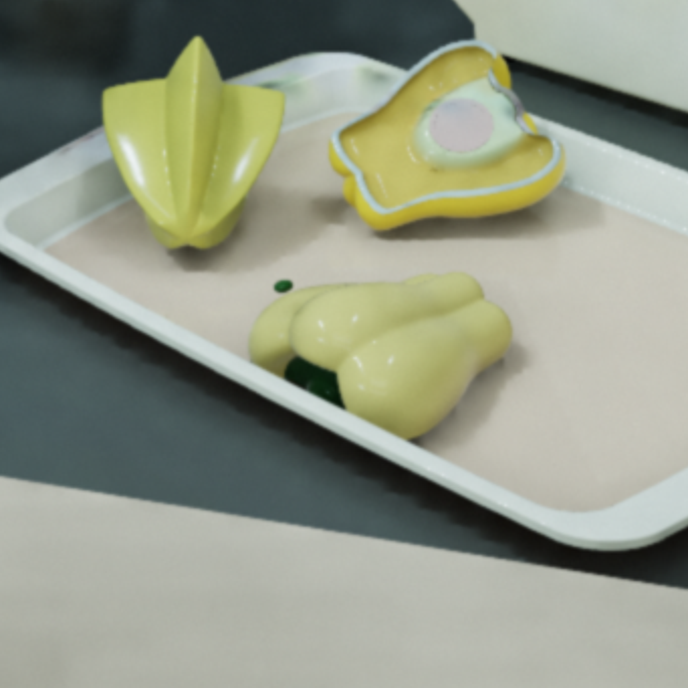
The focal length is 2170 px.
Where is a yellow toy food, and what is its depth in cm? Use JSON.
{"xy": [160, 150], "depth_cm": 55.6}
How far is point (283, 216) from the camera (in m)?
0.578
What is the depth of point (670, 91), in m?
0.620
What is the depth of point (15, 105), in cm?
64.8
